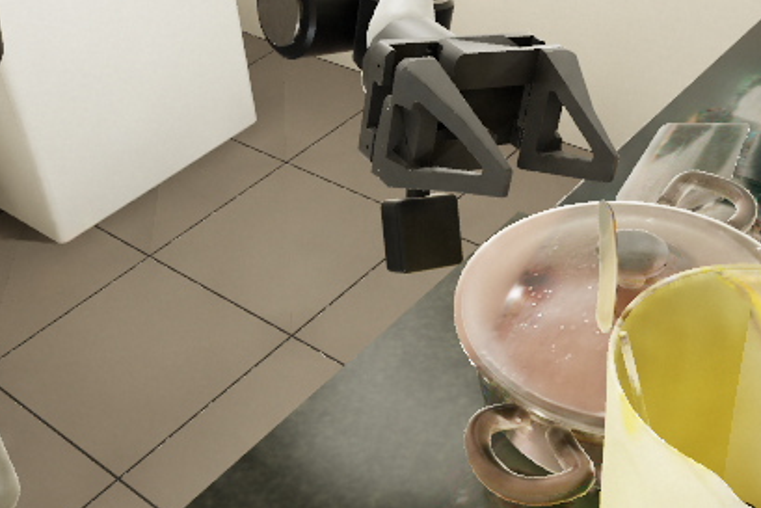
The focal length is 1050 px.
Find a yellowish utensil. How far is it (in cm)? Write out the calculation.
Pixel: (601, 315)
Endpoints: (606, 332), (608, 202)
Span in the image = √((608 - 606)² + (332 - 202)²) = 130 px
True span ≈ 5.8 cm
Depth = focal length · true span / span in the image = 1050 · 5.8 / 130 = 46.8 cm
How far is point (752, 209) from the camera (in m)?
0.78
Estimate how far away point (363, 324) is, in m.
2.15
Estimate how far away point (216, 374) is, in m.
2.07
